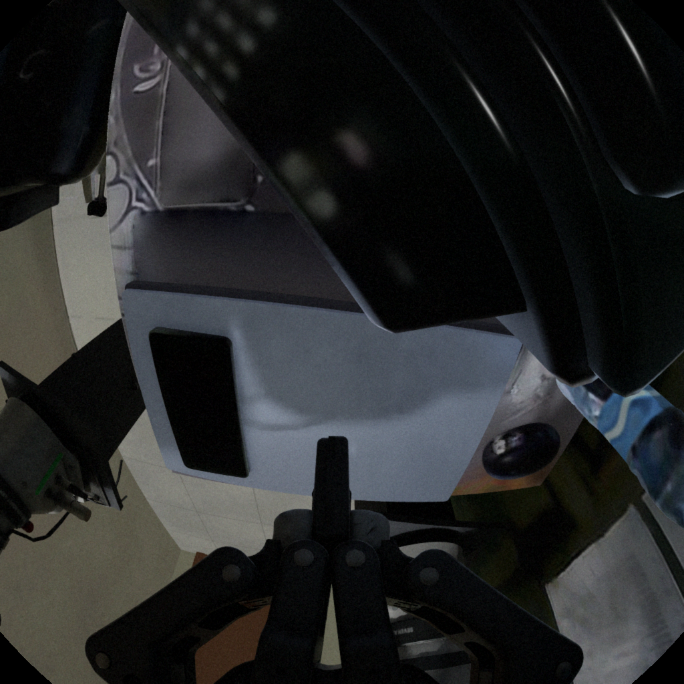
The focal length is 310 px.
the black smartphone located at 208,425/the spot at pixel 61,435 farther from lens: spot at pixel 61,435
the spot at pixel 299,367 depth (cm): 23
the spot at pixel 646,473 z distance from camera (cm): 12
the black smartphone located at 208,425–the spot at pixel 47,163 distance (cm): 66
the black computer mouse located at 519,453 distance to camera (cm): 26
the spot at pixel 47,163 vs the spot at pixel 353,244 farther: spot at pixel 47,163
